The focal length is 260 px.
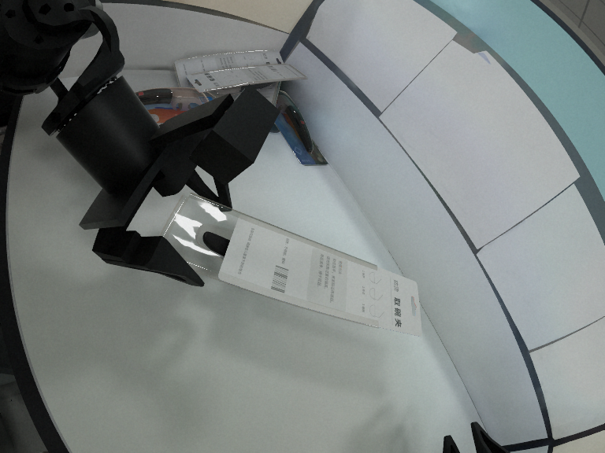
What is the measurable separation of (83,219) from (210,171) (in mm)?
112

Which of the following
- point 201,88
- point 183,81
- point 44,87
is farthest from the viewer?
point 183,81

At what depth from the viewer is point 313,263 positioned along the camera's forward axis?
0.244 meters

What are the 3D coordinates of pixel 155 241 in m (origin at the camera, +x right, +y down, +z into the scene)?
(-0.085, 0.008, 0.136)

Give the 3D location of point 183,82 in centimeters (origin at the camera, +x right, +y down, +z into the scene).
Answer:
(-20.4, -24.6, 37.5)

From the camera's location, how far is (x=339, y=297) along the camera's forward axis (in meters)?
0.235

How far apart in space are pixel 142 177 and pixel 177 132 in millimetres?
39

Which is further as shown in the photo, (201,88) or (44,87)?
(201,88)

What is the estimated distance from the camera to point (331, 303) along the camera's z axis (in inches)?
8.95

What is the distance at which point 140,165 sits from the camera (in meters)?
0.133

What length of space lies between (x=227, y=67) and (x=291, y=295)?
1.393 ft

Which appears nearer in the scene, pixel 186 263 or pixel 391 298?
pixel 186 263

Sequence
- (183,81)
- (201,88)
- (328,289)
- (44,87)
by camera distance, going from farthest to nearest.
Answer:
(183,81) > (201,88) > (328,289) > (44,87)

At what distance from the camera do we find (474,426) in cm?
19.8

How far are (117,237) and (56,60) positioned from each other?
0.122 m

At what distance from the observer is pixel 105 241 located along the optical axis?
0.143 meters

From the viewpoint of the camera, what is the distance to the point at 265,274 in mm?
216

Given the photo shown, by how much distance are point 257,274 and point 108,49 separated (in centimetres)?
19.2

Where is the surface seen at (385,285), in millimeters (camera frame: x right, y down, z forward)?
(89, 63, 268)

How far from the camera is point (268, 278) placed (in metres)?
0.215

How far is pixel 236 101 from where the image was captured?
0.108 meters

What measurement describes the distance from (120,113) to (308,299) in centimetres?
19.5

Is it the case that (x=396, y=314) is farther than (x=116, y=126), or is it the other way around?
(x=396, y=314)
